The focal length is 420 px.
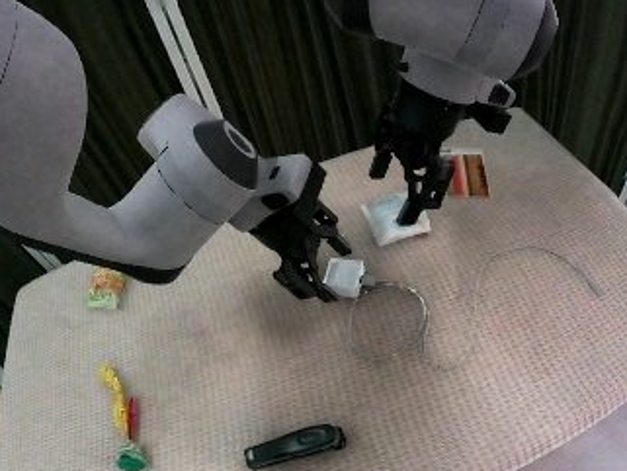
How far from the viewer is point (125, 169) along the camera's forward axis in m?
0.808

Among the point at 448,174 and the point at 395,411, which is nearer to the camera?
the point at 448,174

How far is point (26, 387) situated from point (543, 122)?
1.238 m

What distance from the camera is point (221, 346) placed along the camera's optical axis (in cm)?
60.1

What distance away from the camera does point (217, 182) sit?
369mm

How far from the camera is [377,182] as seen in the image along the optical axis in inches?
29.75

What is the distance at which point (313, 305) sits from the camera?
615mm

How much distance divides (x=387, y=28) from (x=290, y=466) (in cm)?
48.3

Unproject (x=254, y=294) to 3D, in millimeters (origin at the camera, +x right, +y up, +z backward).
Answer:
(-92, -91, -651)

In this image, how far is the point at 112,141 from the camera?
0.755m

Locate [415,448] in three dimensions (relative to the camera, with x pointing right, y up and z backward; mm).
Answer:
(123, -255, -452)

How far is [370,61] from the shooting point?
0.809 meters

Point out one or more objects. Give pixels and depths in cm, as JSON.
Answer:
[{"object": "white charger block", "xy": [350, 272], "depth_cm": 60.7}, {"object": "black hair clipper", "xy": [309, 446], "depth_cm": 45.5}]

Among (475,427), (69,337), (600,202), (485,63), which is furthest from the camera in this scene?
(69,337)

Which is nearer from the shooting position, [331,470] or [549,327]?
[331,470]

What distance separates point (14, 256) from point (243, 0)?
29.73 inches

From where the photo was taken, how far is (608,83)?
753 millimetres

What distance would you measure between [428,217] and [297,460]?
0.428 m
